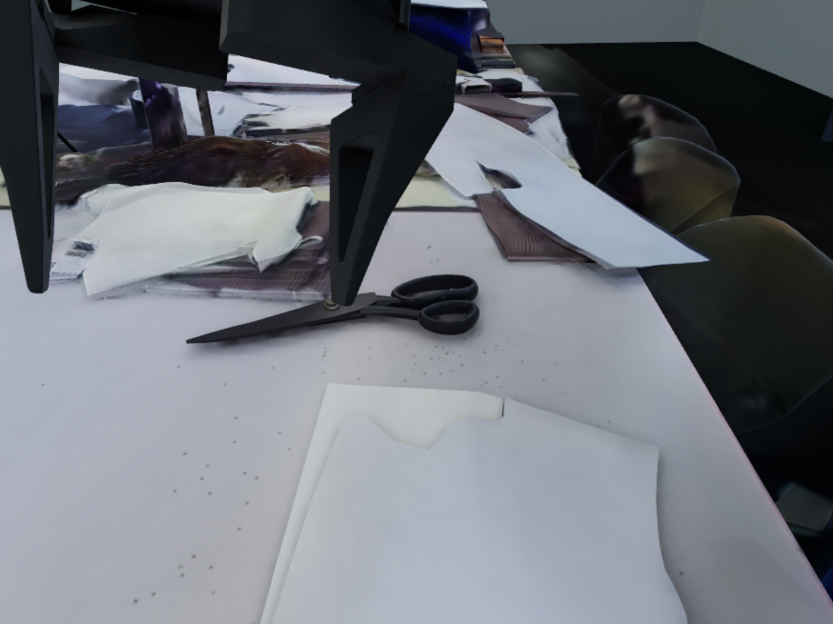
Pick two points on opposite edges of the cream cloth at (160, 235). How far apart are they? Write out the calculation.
Real size ≈ 28.6 cm
Endpoints: (75, 247), (304, 217)
Size in pixels = √((304 - 75)² + (247 - 217)²) = 231 px
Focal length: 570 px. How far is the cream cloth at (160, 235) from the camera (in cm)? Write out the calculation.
Depth = focal length · real size / size in pixels = 570 · 28.6 / 231 = 70.6 cm
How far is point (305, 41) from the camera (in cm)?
15.9
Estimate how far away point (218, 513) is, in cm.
37.3
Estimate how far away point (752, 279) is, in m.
1.554
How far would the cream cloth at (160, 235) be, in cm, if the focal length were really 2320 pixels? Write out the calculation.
Depth = focal length · real size / size in pixels = 2320 · 28.6 / 231 = 287.2 cm
